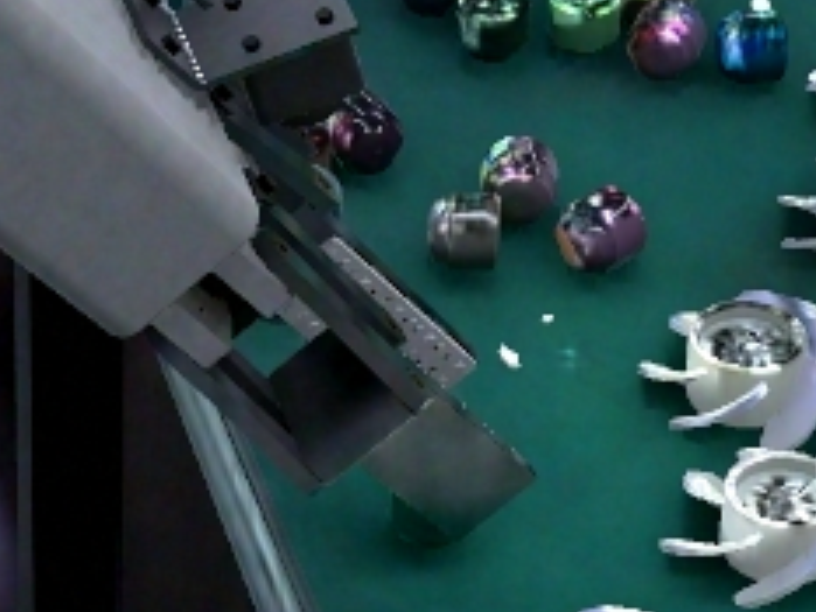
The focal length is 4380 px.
<question>Width of the purple cylinder at x=611, y=243 greater than 2 inches? (yes/no)</question>
<answer>No</answer>
<question>Tell me the distance between the camera and the purple cylinder at x=611, y=243. Reply in plain English.</question>
<answer>I'd estimate 42 inches.</answer>
